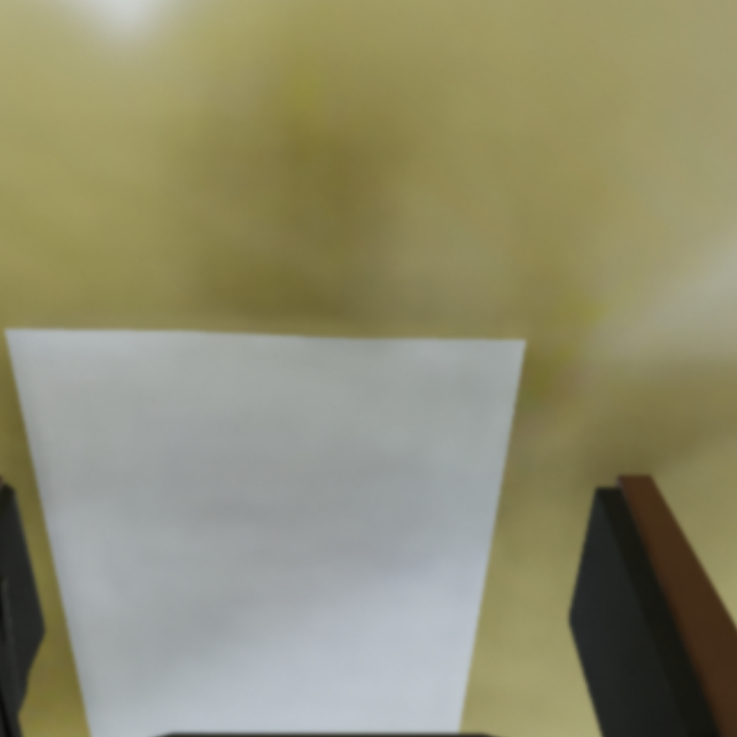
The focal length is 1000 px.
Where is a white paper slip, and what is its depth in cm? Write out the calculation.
Location: (269, 522)
Endpoints: (57, 575), (502, 481)
Size in pixels = √((502 − 57)² + (575 − 481)²) = 455 px
Physical size ≈ 7.4 cm
Distance = focal length × physical size ÷ size in pixels = 1000 × 7.4 ÷ 455 = 16.3 cm
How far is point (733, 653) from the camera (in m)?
0.103
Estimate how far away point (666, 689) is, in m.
0.102
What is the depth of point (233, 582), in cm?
16.5
